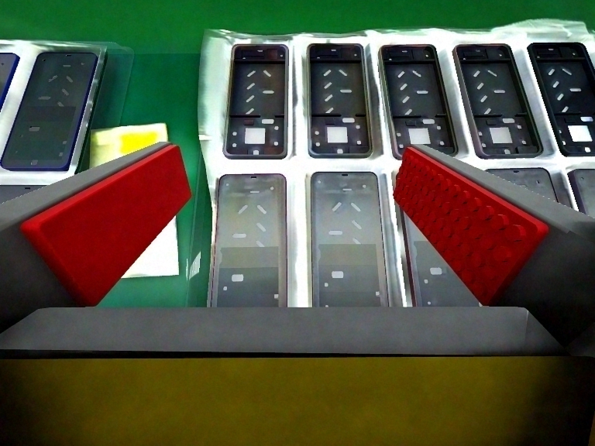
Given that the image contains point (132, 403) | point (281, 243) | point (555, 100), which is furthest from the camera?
point (555, 100)

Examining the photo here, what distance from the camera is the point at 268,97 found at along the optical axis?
285 mm

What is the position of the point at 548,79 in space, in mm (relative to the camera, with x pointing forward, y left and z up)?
(293, -323, 184)

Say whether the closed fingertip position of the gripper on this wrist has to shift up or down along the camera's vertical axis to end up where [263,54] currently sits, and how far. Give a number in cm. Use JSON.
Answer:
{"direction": "up", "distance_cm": 19.5}

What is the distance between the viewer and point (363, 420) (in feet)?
0.052

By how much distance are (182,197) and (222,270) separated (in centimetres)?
15.4

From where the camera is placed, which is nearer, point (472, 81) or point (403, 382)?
point (403, 382)

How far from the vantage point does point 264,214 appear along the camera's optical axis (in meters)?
0.242

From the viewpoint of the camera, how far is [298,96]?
27.4 cm

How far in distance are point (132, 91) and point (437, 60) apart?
39.5 centimetres

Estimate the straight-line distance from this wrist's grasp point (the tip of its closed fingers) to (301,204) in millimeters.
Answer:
138

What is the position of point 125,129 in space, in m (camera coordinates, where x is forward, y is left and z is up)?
(0.279, 0.211, 0.114)

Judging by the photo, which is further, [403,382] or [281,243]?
[281,243]

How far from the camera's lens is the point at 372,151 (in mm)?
260

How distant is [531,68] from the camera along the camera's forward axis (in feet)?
0.937

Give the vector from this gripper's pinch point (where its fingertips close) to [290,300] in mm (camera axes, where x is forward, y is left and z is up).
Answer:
(126, 5, -105)

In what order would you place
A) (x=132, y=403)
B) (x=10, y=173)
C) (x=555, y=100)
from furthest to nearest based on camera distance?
(x=555, y=100), (x=10, y=173), (x=132, y=403)

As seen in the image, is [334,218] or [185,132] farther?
[185,132]

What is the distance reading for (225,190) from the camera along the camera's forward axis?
0.815 feet

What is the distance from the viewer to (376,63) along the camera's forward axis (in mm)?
286

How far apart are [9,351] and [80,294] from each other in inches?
1.30

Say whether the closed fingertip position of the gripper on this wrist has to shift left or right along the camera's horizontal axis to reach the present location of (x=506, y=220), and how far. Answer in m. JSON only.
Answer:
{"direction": "right", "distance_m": 0.044}

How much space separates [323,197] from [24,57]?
16.13 inches

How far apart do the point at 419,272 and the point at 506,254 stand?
8.10 inches

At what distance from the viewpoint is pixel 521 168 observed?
0.256m

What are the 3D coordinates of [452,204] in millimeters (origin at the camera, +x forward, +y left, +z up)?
(61, -42, 5)
